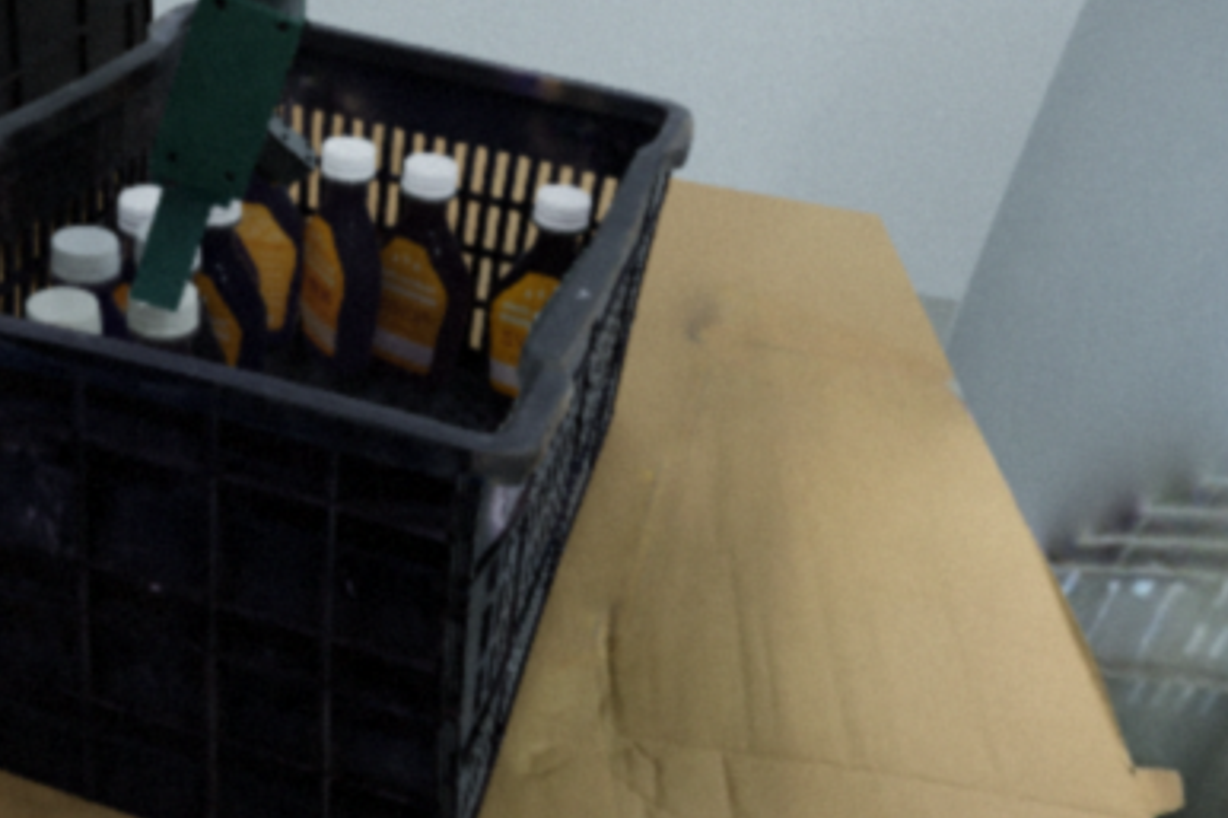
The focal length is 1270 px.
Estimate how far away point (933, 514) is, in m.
0.941
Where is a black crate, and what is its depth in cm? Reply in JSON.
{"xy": [252, 647], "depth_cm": 53.9}
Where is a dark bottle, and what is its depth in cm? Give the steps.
Pixel: (338, 253)
Edges: (341, 137), (341, 374)
Size in pixels = 374 - 137 = 237 px
Physical size ~ 17.4 cm
Depth = focal length * physical size / size in pixels = 1270 * 17.4 / 237 = 93.2 cm
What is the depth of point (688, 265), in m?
1.226
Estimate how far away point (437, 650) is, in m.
0.511
